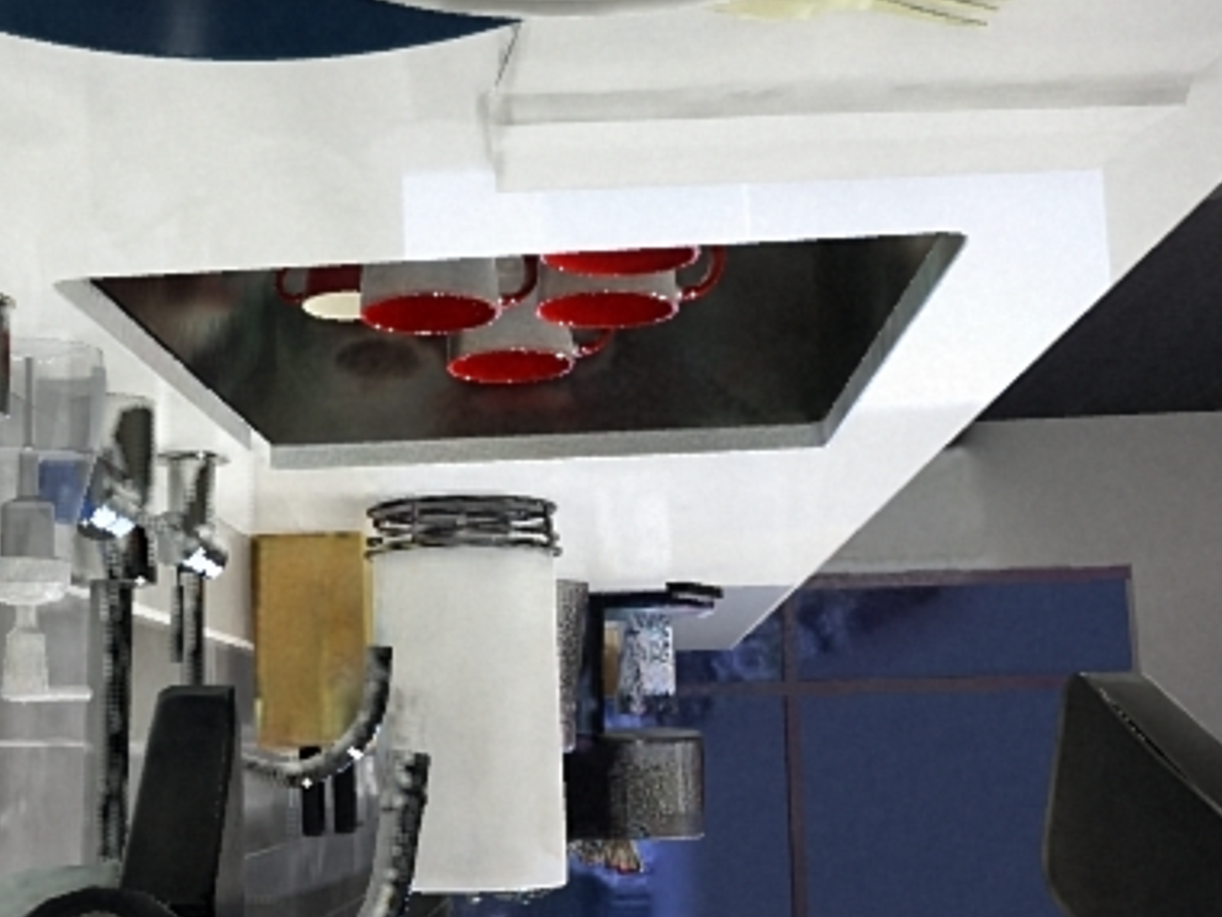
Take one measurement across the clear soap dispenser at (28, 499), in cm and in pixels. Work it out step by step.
Real size ≈ 18.4 cm
Edges: (17, 700), (38, 338)
Apparent size = √((38 - 17)² + (700 - 338)²) = 363 px
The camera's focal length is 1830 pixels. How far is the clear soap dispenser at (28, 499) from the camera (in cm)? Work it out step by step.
Distance from the camera = focal length × real size / apparent size = 1830 × 18.4 / 363 = 92.8 cm
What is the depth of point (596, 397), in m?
1.37
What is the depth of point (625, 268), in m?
1.10
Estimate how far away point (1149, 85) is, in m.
0.61
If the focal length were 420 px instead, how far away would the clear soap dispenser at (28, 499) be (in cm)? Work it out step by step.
Distance from the camera = focal length × real size / apparent size = 420 × 18.4 / 363 = 21.3 cm
